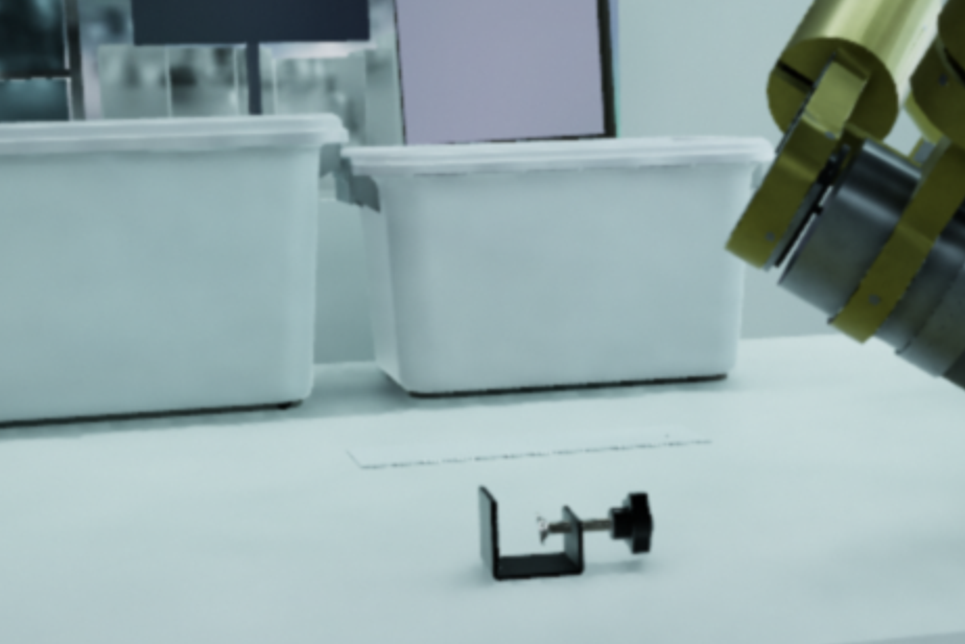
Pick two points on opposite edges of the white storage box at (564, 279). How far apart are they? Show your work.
True span ≈ 37.3 cm
Edge pixels: (368, 277), (743, 281)
Apparent span = √((743 - 368)² + (281 - 277)²) = 375 px
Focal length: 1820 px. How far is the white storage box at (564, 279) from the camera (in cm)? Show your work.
Depth = focal length × true span / apparent span = 1820 × 37.3 / 375 = 181.0 cm
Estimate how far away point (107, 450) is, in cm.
153.6
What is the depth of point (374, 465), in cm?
143.3
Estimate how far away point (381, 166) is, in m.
1.68
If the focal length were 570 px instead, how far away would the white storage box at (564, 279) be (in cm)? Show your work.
Depth = focal length × true span / apparent span = 570 × 37.3 / 375 = 56.7 cm
